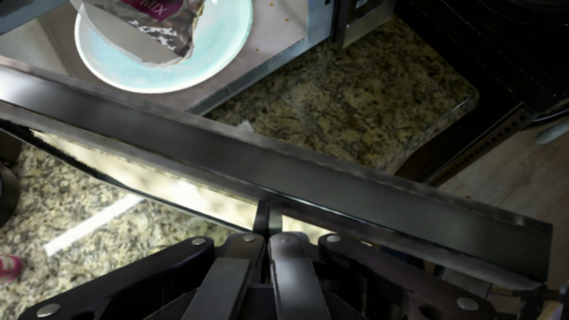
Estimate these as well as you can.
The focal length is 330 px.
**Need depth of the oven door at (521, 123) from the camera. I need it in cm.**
48.4

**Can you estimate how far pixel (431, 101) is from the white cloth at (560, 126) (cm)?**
31.9

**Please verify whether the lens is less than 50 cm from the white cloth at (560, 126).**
Nope.

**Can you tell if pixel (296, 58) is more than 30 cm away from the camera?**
Yep.

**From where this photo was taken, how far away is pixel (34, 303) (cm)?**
41.7

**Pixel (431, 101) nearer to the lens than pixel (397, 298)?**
Nope.

